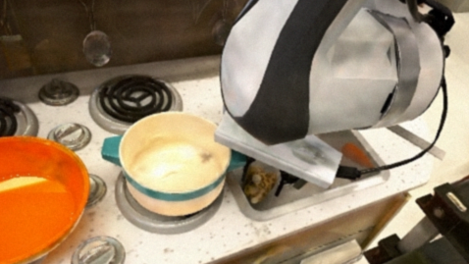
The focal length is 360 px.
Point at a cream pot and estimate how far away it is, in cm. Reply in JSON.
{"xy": [172, 175], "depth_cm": 45.0}
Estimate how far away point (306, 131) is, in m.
0.253
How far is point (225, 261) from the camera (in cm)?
43.5
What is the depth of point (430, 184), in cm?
136.7
